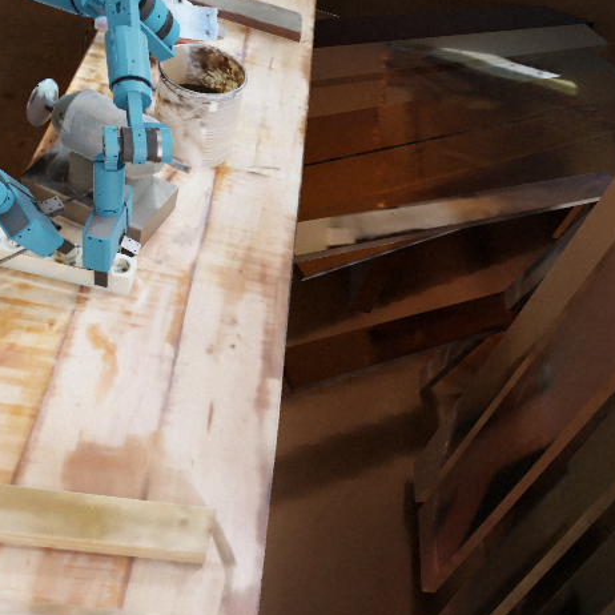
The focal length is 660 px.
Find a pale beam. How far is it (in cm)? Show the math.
Position in the image: (63, 521)
Endpoints: (35, 545), (41, 488)
Size in pixels = sqrt((41 - 35)^2 + (545 - 488)^2) = 57 px
Real size: about 7.7 cm
Distance = focal length * real size / size in pixels = 660 * 7.7 / 57 = 89.2 cm
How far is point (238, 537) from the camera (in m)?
1.03
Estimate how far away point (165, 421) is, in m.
1.12
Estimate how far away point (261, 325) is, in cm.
130.5
